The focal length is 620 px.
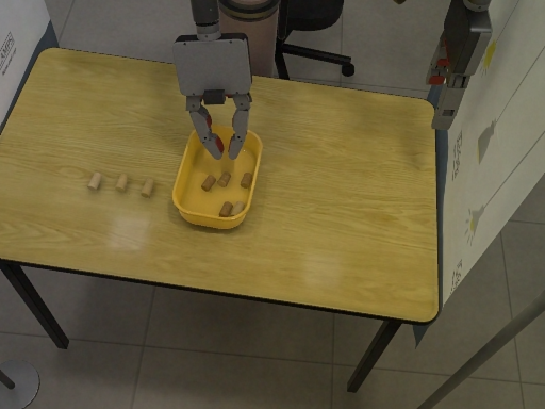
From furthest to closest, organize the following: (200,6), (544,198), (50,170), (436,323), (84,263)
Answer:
1. (544,198)
2. (436,323)
3. (50,170)
4. (84,263)
5. (200,6)

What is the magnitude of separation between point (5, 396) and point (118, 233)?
856 mm

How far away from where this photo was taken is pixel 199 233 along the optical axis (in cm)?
132.5

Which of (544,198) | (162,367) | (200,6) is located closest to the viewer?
(200,6)

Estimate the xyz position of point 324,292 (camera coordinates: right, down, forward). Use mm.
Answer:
(107, 181, 1271)

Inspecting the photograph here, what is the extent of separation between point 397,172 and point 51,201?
78.4cm

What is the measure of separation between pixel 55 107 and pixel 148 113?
22.2cm

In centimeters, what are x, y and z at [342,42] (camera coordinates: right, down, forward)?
(30.6, -71.3, 270.5)

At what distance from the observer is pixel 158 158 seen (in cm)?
142.2

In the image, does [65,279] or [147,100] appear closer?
[147,100]

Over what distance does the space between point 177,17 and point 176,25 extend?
1.86 inches

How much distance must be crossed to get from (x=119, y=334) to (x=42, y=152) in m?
0.764

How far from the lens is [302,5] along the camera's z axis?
82.87 inches

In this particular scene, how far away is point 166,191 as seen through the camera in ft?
4.516

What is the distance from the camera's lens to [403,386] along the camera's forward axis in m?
1.925

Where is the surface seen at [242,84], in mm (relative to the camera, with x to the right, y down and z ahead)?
(-60, -238, 1222)

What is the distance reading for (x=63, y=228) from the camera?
1312 millimetres

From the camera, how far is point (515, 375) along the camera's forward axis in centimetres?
196.4

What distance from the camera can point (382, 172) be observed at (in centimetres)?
143.9

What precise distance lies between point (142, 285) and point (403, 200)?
3.337ft

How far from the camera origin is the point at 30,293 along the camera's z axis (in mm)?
1563

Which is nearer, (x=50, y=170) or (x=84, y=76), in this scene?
(x=50, y=170)

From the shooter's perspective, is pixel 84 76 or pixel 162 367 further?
pixel 162 367
